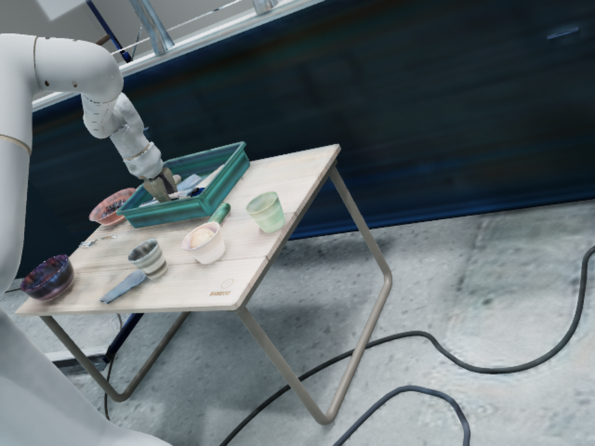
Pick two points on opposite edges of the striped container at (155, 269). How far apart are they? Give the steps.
True size: about 6.5 cm
Opposite edges: (136, 266), (163, 254)
Apparent size = sqrt((163 - 136)^2 + (266 - 254)^2) = 30 px
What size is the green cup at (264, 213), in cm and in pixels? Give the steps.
True size: about 9.3 cm
Opposite edges: (259, 195), (271, 233)
Apparent size = sqrt((271 - 259)^2 + (233 - 195)^2) = 40 px
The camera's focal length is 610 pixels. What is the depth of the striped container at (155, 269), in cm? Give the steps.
Distance from the camera = focal length * true size / apparent size = 610 * 6.5 / 30 = 132.2 cm
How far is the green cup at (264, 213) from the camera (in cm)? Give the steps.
Distance from the camera = focal length * true size / apparent size = 610 * 9.3 / 40 = 141.8 cm
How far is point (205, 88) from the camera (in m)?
1.920
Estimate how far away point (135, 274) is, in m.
1.472
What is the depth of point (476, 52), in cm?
153.0
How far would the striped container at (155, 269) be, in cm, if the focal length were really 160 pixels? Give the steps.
Distance from the camera = focal length * true size / apparent size = 160 * 6.5 / 30 = 34.7 cm
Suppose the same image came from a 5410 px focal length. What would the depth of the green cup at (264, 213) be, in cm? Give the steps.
Distance from the camera = focal length * true size / apparent size = 5410 * 9.3 / 40 = 1257.8 cm
